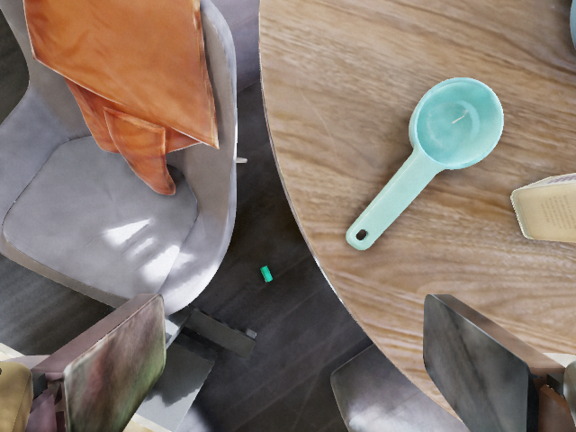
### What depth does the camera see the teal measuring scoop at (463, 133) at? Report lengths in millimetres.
~248mm

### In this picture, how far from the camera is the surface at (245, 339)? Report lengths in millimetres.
~1161mm

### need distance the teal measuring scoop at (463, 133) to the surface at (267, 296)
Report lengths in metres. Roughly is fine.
~1.11m

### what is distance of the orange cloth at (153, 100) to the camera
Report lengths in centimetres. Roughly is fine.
~63cm

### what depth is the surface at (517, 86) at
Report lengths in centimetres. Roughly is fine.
~26cm

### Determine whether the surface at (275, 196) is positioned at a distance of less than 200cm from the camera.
yes

